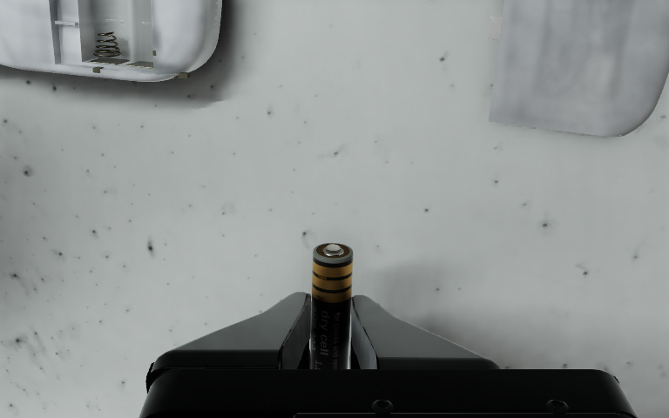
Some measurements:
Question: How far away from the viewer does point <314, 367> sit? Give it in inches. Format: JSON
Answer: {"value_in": 7.7}

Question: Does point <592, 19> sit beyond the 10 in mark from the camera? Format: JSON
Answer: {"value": false}

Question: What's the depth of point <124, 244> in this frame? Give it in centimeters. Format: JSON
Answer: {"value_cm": 24.0}

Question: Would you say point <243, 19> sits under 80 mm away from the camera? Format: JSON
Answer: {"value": false}

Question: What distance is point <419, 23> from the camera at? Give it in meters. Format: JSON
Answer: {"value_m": 0.194}

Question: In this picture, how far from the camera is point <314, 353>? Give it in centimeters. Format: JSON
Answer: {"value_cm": 19.4}

